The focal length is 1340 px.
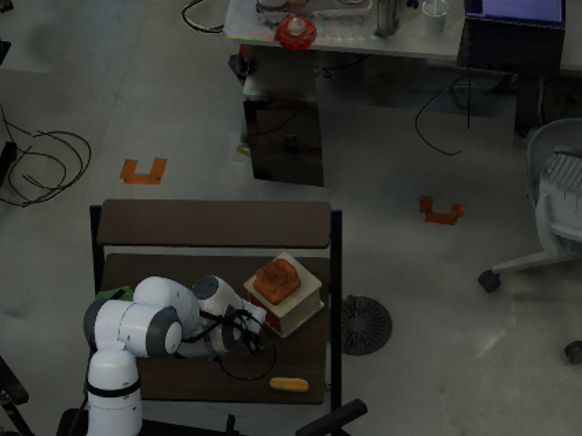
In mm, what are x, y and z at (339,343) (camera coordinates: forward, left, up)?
(3734, -134, -349)

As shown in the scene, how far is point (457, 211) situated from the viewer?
15.095 feet

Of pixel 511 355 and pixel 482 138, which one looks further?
pixel 482 138

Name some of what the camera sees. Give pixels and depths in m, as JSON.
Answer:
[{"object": "yellow toy bread", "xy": [297, 385], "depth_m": 3.428}, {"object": "orange plush toy", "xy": [271, 285], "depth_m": 3.439}, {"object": "light grey chair", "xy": [560, 171], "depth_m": 3.816}]

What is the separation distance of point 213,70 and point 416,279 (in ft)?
3.917

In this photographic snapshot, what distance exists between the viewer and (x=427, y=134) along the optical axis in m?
4.803

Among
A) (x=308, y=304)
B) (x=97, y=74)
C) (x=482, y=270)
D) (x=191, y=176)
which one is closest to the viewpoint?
(x=308, y=304)

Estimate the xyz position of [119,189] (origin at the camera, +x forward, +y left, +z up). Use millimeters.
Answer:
(4751, 611, 103)

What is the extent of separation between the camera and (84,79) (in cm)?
506.2

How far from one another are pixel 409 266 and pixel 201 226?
1.088m

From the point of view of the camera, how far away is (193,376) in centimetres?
348.7

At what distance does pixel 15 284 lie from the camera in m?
4.546

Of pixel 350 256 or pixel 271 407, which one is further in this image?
pixel 350 256

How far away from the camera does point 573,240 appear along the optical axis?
3.942 meters

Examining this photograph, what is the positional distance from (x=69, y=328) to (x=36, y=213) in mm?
499

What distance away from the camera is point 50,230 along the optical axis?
4.666m

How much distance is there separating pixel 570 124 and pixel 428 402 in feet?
3.219

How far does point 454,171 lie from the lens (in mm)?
4700
